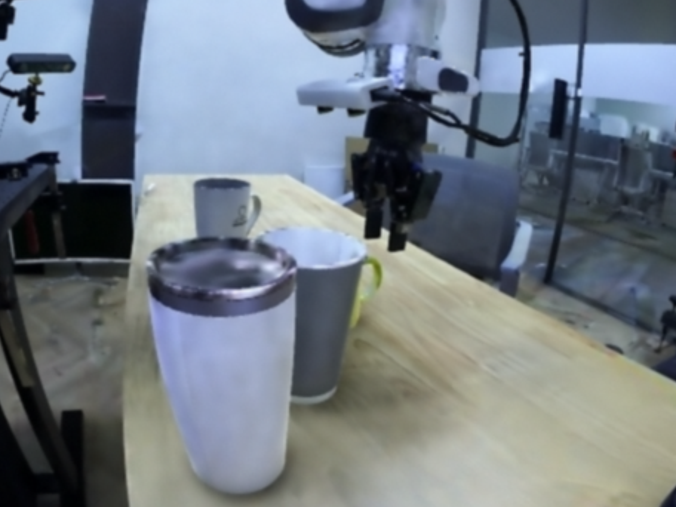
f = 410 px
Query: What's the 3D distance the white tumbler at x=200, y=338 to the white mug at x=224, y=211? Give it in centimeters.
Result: Approximately 37.8 centimetres
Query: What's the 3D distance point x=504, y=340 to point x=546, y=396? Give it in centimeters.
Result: Approximately 11.2 centimetres
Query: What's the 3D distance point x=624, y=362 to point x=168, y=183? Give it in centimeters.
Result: Approximately 118.4 centimetres
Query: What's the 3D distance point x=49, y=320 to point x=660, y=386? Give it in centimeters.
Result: Approximately 199.2 centimetres
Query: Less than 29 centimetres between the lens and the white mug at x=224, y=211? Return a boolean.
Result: False
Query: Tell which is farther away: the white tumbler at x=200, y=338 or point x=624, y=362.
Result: Point x=624, y=362
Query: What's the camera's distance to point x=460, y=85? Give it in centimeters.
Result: Approximately 37.4 centimetres
